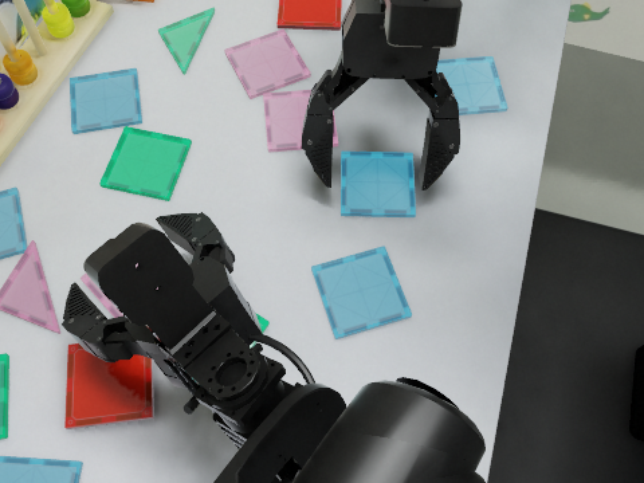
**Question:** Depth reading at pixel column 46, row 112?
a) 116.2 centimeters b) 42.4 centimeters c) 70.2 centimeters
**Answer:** c

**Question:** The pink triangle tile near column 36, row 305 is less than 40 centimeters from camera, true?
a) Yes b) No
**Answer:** b

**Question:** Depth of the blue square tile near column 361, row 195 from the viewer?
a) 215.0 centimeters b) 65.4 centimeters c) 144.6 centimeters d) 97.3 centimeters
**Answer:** b

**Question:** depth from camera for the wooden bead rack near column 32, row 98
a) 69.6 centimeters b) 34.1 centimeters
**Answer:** a

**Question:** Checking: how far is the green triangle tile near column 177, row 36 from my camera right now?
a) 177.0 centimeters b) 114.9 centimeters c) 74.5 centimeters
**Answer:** c

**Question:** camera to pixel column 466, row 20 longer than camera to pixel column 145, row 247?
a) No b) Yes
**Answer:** b

